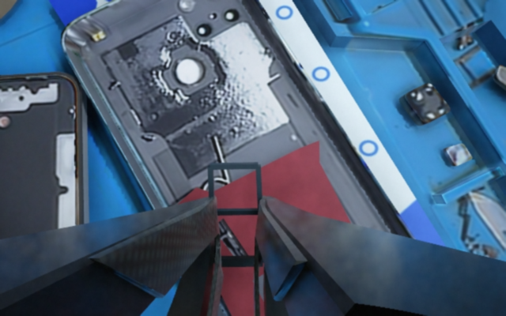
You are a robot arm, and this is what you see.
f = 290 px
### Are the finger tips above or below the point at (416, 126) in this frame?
Below.

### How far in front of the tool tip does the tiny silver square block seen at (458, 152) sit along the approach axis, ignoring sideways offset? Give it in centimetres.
4.4 cm.

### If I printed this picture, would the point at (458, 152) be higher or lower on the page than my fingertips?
Higher.

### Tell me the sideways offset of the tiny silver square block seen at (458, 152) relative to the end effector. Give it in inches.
Right by 3.6 in.

